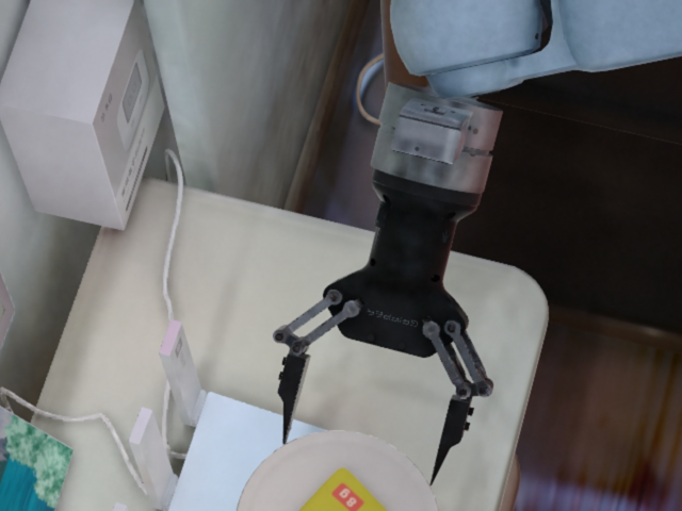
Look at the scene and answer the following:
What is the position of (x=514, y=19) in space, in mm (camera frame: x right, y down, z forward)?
(106, -144, 1352)

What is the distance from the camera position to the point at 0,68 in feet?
5.078

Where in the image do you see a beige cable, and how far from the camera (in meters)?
(367, 116), 2.199 meters

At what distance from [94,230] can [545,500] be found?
49.1 cm

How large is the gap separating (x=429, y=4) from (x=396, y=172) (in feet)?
0.348

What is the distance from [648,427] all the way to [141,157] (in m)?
0.630

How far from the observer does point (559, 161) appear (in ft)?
6.951

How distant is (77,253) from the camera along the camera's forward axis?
6.122ft

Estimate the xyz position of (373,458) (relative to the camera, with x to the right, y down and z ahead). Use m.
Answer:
(0.021, 0.131, 1.423)

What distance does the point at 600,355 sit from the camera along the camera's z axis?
209.7cm

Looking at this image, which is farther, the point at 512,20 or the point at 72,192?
the point at 72,192

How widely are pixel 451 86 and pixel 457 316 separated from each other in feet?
0.479

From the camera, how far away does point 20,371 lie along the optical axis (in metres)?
1.777

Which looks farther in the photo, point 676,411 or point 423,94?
point 676,411

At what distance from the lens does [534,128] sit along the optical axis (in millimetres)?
2134

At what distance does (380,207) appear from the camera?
1393 millimetres

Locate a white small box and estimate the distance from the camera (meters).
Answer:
(99, 122), 1.540 meters

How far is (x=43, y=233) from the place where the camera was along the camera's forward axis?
1.749 meters

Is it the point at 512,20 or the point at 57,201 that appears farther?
the point at 57,201

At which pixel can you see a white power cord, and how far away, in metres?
(166, 259), 1.660 metres
